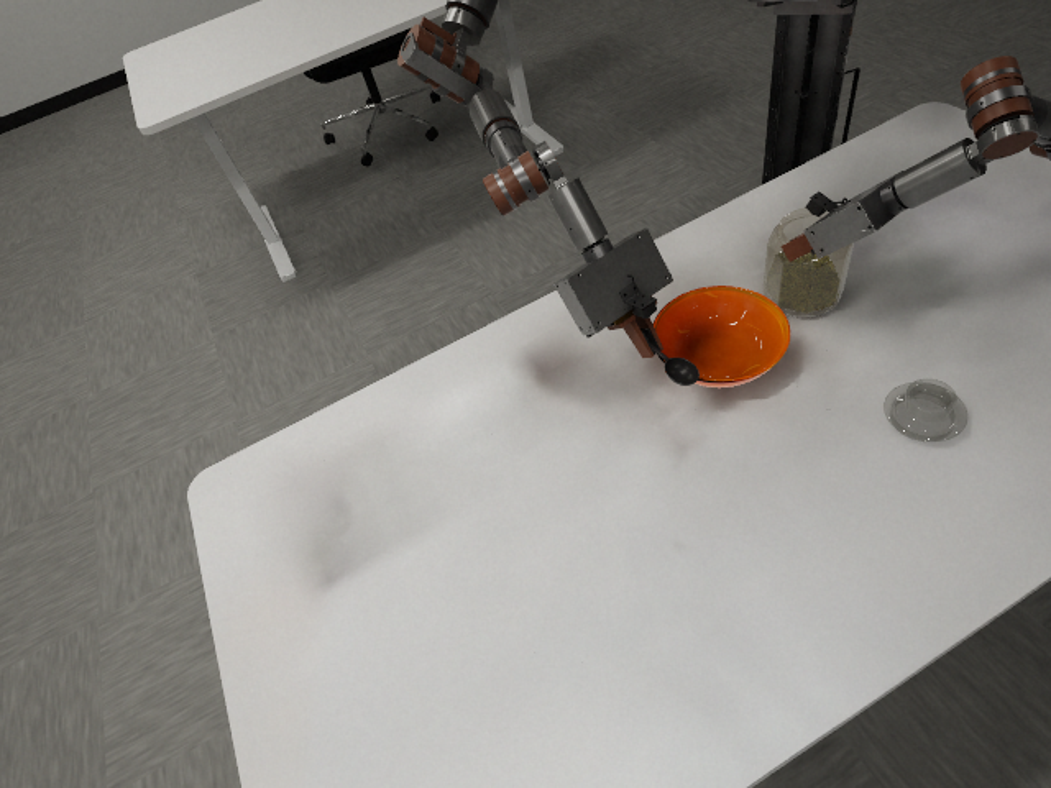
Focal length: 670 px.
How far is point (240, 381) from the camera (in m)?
2.41
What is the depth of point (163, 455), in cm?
224.8
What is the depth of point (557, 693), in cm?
78.2
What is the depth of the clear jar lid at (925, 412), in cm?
90.8
